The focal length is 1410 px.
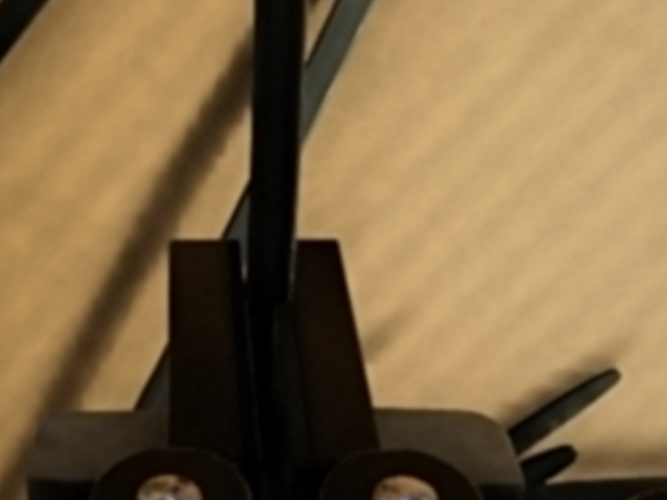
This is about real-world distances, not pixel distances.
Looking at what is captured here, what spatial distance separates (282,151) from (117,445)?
0.097 ft

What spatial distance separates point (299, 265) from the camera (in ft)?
0.452

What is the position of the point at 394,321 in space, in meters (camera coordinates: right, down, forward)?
(0.008, 0.010, 0.196)

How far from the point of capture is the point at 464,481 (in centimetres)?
10.5

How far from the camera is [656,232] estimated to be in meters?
0.193

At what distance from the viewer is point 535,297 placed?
19.6 cm

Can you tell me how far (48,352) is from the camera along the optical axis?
0.636 ft

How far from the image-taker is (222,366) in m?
0.122

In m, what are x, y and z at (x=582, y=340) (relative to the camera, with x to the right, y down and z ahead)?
(0.034, 0.012, 0.201)

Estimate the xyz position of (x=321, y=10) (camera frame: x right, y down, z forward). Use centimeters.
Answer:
(-0.1, -2.9, 17.3)

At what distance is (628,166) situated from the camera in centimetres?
18.8

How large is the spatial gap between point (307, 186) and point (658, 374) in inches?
2.30

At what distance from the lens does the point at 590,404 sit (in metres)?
0.205

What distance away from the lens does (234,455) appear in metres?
0.111
